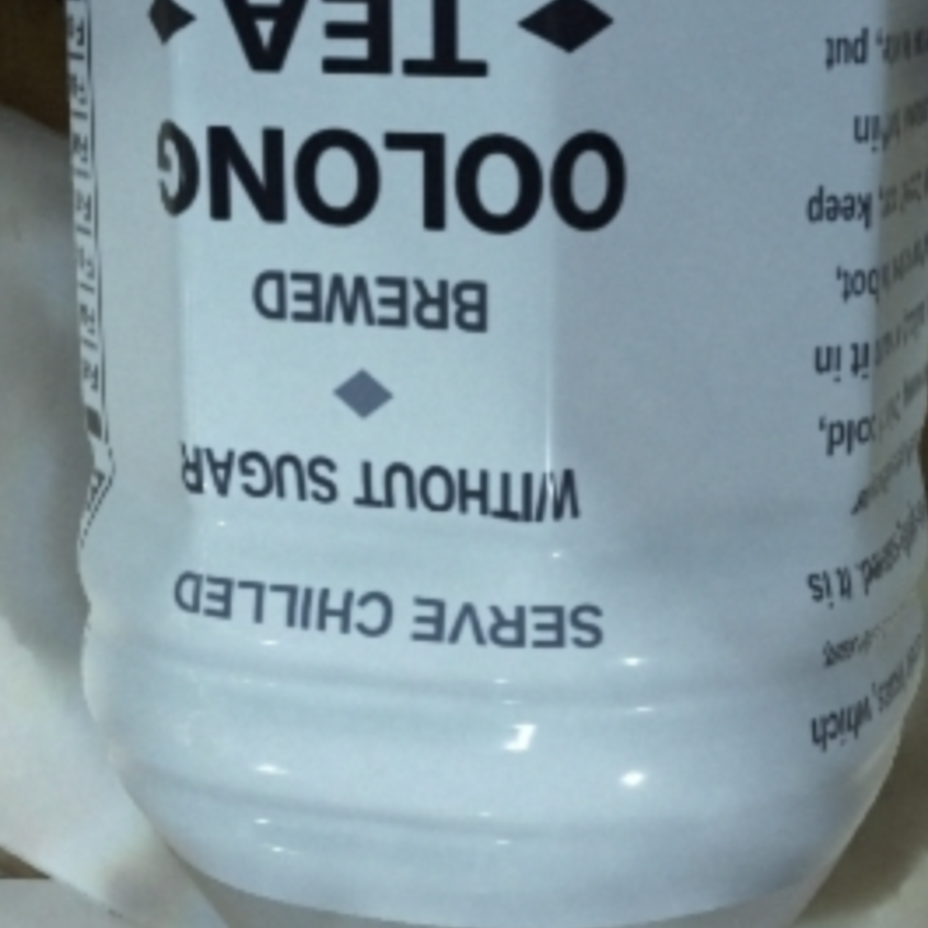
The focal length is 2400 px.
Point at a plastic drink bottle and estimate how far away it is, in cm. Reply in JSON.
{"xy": [621, 400], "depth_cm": 16.1}
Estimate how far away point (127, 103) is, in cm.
17.2
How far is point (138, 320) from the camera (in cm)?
17.5
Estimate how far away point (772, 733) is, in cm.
16.9
